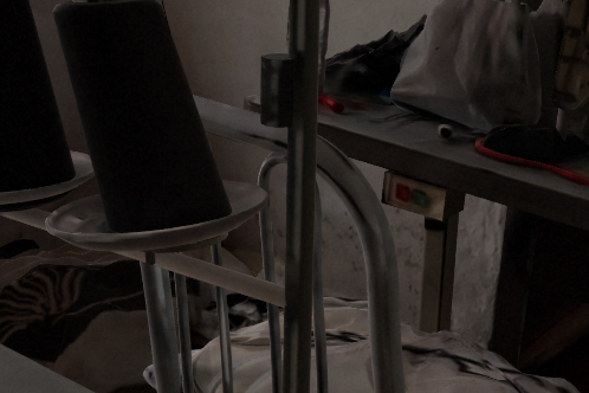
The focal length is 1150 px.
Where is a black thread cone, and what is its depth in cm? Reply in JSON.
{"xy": [148, 94], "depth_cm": 64.5}
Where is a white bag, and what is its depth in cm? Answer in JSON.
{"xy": [446, 68], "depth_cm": 171.7}
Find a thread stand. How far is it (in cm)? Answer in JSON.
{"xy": [89, 231], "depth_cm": 68.0}
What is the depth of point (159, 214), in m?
0.657
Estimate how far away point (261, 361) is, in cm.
142.8
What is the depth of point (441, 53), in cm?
172.8
